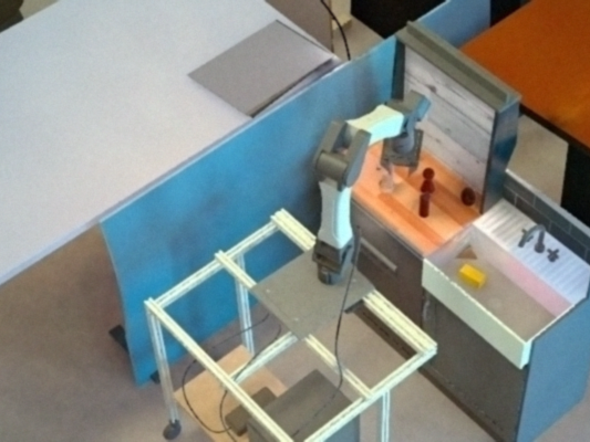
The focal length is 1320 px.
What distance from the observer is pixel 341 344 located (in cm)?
371.8

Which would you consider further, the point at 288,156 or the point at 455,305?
the point at 288,156

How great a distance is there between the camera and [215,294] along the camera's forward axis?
3.63 metres

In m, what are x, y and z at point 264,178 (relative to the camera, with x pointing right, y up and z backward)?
(-0.080, 0.109, -3.403)

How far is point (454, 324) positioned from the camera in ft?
10.90

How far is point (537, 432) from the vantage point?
3.48m

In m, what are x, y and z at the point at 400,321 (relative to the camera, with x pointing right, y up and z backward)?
(0.241, -0.229, -3.031)

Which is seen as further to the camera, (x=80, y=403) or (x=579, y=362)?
(x=80, y=403)

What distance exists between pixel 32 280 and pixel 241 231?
0.77 m

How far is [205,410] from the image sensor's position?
3.40 meters

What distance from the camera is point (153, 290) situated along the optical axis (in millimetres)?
3365

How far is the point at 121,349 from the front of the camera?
373.4 cm

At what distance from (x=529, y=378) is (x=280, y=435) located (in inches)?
26.80

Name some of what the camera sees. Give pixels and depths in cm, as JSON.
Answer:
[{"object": "yellow block", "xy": [471, 274], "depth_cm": 326.3}, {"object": "flat rectangular panel", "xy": [259, 70], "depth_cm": 340.3}]

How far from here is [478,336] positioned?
10.679 feet

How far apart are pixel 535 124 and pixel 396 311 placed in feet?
4.57

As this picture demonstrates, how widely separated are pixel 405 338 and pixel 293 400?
1.014ft

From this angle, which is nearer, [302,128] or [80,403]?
[302,128]
